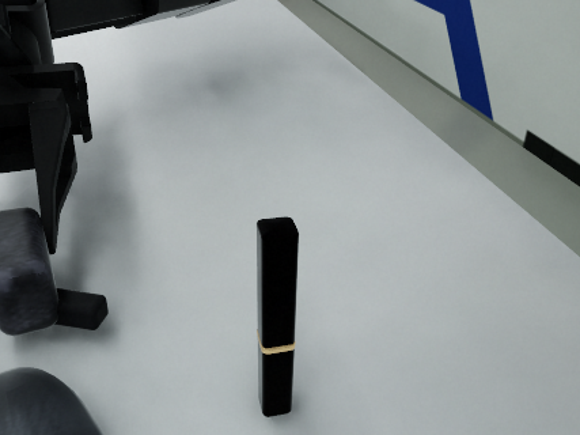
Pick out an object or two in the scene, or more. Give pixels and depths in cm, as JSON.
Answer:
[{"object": "black lipstick tube", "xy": [272, 258], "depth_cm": 22.2}, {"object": "black power adapter", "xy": [22, 305], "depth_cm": 28.5}]

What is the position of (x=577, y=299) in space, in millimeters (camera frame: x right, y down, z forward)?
(171, 49, 346)

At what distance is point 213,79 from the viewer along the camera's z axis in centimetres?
66.4

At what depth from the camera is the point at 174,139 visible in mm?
525

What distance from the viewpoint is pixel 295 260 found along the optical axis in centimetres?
22.6

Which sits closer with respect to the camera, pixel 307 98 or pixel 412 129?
pixel 412 129

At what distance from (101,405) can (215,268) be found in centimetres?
11.4

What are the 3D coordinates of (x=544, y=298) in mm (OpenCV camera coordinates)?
(151, 48, 347)

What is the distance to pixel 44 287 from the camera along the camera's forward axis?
287mm

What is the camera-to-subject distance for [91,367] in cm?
29.4

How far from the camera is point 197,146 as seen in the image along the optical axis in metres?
0.515

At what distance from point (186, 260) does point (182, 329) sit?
6.3 centimetres

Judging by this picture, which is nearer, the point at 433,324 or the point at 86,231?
the point at 433,324

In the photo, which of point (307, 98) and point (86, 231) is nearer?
point (86, 231)

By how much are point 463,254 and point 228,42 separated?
0.520 m

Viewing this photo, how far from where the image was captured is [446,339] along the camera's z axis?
31.6cm

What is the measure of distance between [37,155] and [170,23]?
1.953ft

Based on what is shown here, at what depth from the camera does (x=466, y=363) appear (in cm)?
30.1
